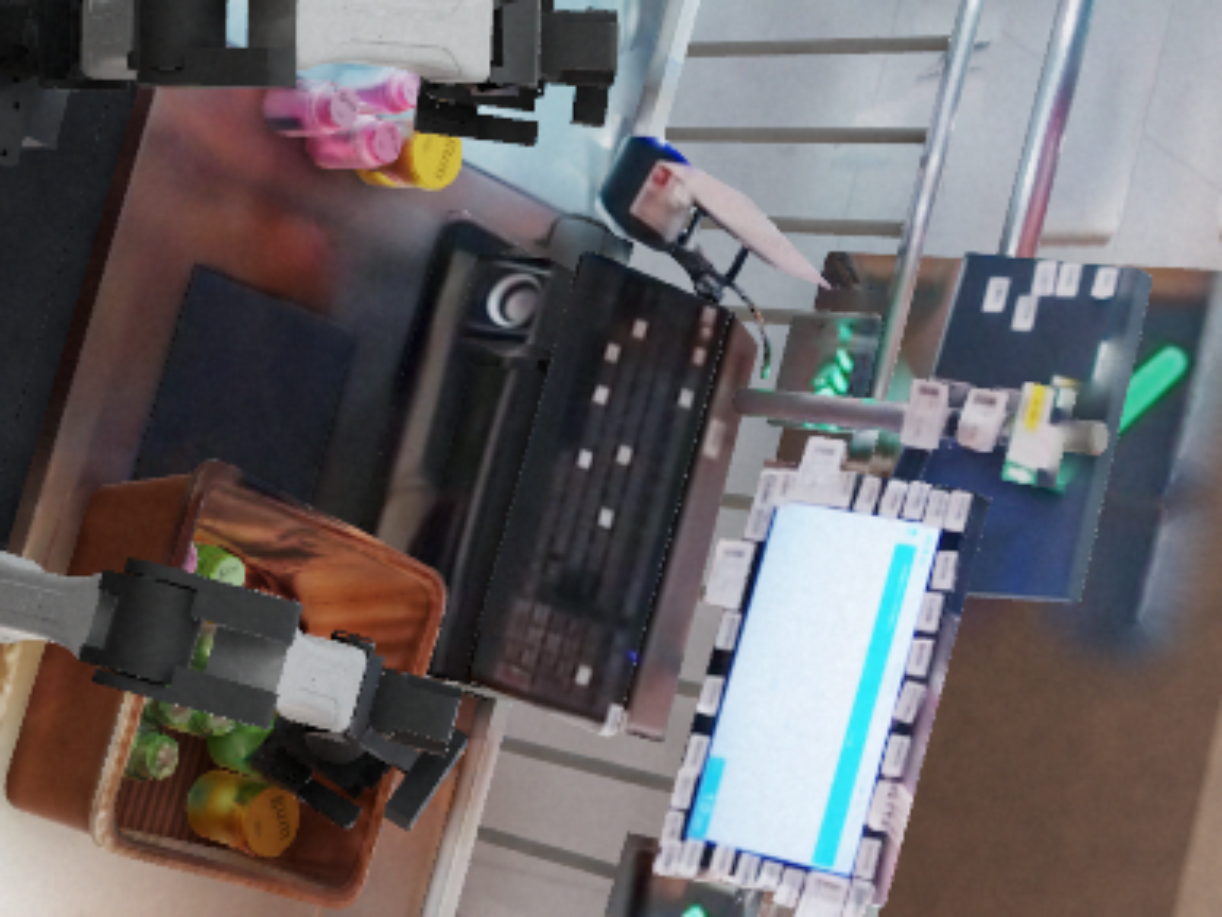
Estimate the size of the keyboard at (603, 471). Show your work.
Actual size ≈ 40.0 cm
Edge pixels: (538, 709), (657, 277)
Apparent size = sqrt((657 - 538)^2 + (709 - 277)^2) = 448 px
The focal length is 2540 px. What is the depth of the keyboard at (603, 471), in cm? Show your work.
Depth = focal length * actual size / apparent size = 2540 * 40.0 / 448 = 226.8 cm
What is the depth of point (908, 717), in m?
2.04
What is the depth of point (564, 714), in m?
2.24
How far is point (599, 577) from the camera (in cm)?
225.4
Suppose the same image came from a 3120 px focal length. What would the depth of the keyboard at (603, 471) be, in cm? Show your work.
Depth = focal length * actual size / apparent size = 3120 * 40.0 / 448 = 278.6 cm
